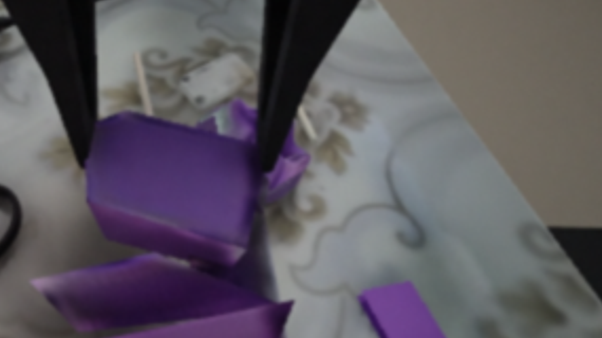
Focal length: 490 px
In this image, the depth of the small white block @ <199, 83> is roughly 0.276 m.
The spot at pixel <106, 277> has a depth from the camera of 0.118 m.
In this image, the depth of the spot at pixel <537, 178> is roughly 1.366 m.
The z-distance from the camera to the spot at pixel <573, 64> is 1.669 m.
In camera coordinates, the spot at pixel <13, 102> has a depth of 0.249 m.
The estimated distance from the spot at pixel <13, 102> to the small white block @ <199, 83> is 0.109 m.
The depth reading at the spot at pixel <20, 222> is 0.201 m.
